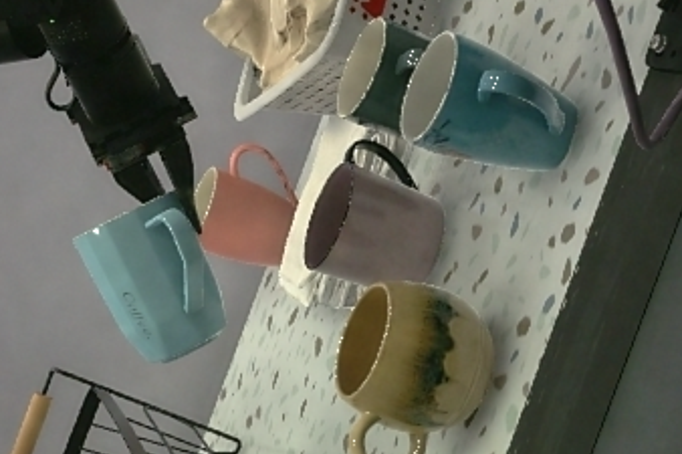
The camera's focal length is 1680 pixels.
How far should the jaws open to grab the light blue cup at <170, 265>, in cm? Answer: 8
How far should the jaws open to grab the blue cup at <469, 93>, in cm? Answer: 7
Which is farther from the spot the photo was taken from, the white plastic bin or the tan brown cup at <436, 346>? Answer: white plastic bin
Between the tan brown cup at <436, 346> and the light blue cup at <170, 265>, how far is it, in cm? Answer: 22
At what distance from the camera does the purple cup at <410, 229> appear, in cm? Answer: 130
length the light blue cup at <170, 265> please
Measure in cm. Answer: 11
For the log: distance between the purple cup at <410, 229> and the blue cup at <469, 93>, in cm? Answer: 21
